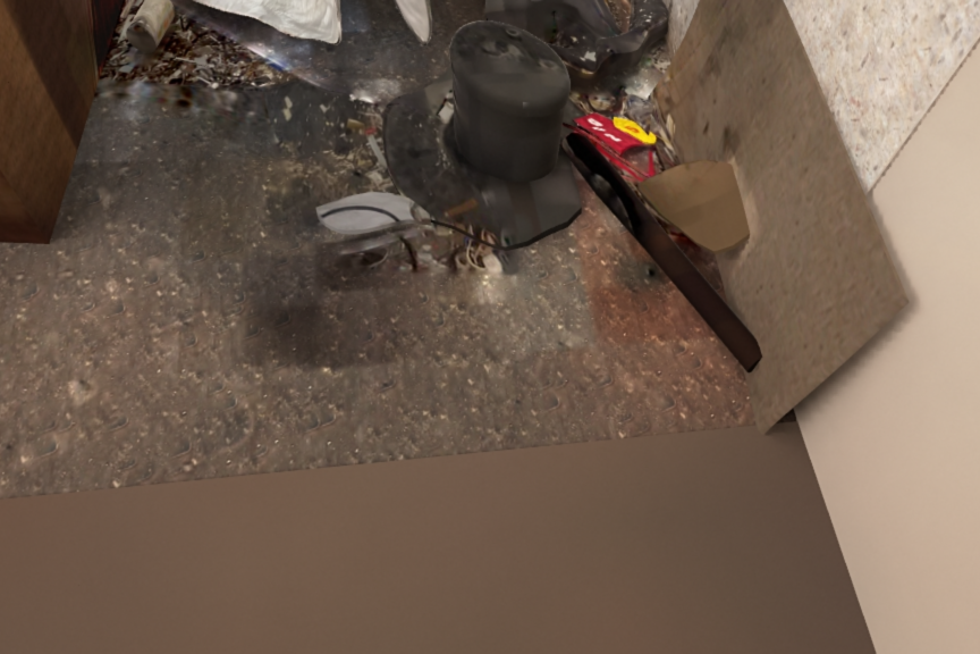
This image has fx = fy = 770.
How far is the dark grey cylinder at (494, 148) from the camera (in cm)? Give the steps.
Real size ~ 20.1 cm
Edge pixels: (430, 216), (567, 71)
Size in the image = sqrt((567 - 430)**2 + (216 - 71)**2) = 199 px
Depth = focal length * real size / size in the image = 770 * 20.1 / 199 = 77.8 cm
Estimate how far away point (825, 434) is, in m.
0.680
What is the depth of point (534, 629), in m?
0.614
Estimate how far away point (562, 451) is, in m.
0.693
